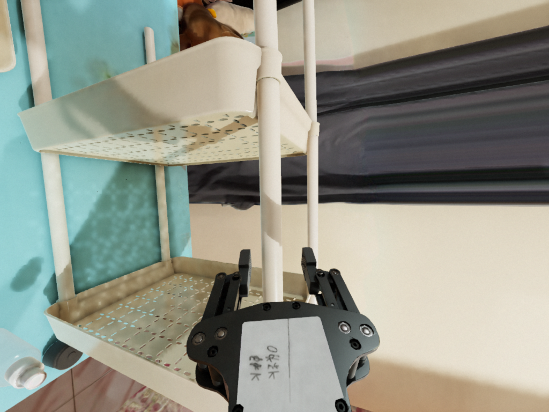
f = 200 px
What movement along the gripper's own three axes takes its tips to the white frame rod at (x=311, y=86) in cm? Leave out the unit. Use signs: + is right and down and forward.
(+7.0, -14.7, +24.7)

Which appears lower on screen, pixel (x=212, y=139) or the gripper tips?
the gripper tips

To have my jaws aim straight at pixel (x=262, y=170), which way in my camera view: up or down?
up

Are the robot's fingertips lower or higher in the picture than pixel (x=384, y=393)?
higher

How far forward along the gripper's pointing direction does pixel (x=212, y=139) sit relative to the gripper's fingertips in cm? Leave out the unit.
15.0

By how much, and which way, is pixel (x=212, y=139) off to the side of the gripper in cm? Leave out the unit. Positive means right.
-7.7

